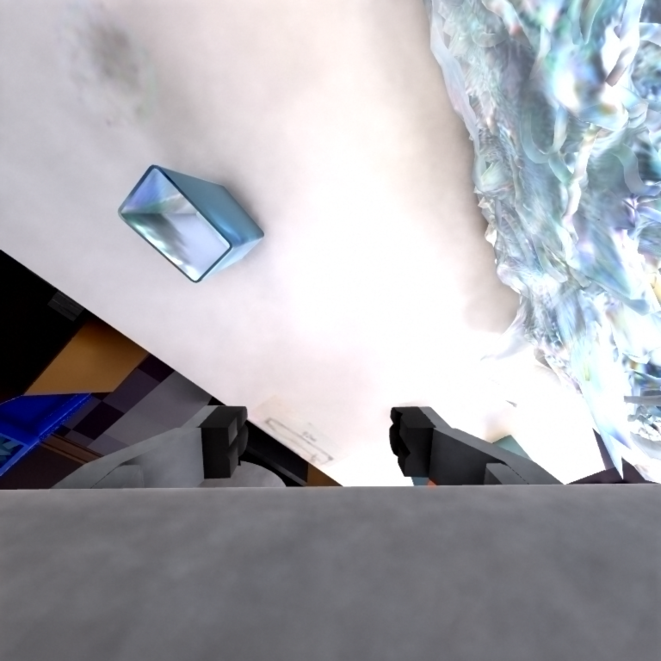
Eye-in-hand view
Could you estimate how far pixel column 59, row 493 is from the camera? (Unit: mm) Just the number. 35
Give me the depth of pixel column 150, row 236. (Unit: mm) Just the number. 105
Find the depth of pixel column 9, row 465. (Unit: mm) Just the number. 846
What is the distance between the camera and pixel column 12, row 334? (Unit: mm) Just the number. 562
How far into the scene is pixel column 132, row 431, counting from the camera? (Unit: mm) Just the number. 1185
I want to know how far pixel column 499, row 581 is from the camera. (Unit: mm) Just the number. 25
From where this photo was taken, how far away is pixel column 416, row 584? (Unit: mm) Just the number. 24
